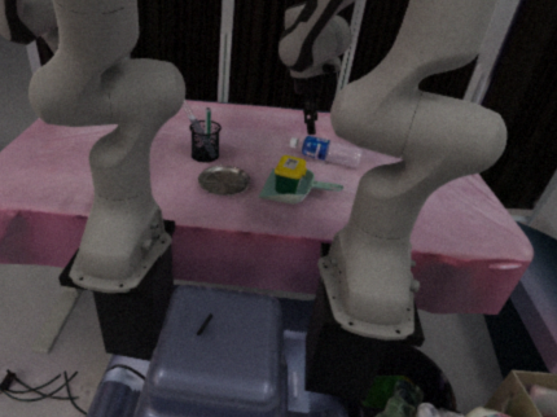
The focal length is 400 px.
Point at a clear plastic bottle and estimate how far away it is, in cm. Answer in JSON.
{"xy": [316, 152], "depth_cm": 117.1}
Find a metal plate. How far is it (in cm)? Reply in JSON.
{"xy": [209, 180], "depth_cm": 108.8}
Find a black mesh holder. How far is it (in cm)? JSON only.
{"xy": [206, 158], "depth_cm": 115.8}
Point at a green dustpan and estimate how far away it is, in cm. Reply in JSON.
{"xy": [305, 181], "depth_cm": 110.1}
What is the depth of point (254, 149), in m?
1.24
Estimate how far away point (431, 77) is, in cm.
155.1
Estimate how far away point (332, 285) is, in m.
0.77
